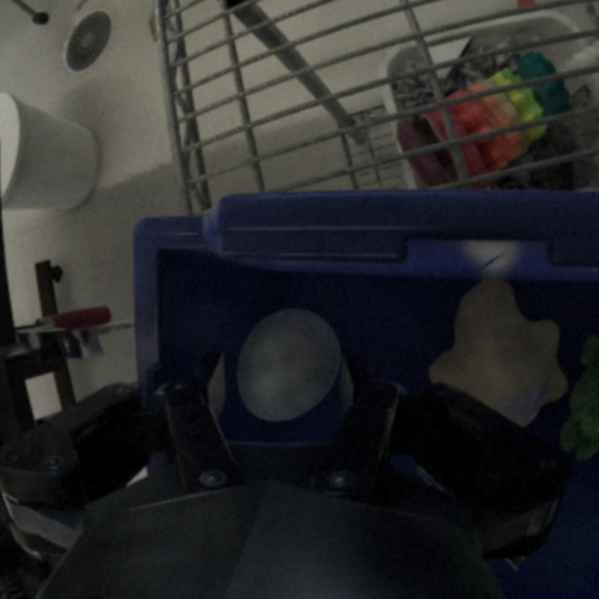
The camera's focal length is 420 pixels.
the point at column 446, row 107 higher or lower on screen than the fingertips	higher
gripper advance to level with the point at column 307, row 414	0.030 m
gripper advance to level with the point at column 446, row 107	0.023 m
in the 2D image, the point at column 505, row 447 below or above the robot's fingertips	below
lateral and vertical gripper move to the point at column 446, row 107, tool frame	0.080 m to the right, then 0.121 m up
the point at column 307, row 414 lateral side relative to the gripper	right
